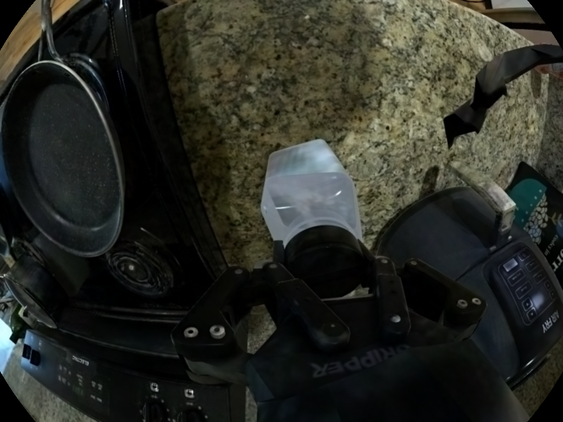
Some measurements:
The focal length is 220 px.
what depth is the spot at pixel (203, 246) at
A) 147 cm B) 67 cm C) 31 cm
Answer:
C
Tell me how far into the scene the black frying pan at (73, 182) sits, measured from the camera.
A) 11 cm B) 6 cm C) 22 cm
Answer:
C
Is the separation between the pot at (51, 289) and the camera under 10 cm?
A) Yes B) No
Answer:
B
Work out whether the spot at pixel (490, 273) or the spot at pixel (469, 86) is the more distant one.
A) the spot at pixel (490, 273) B) the spot at pixel (469, 86)
Answer:
B
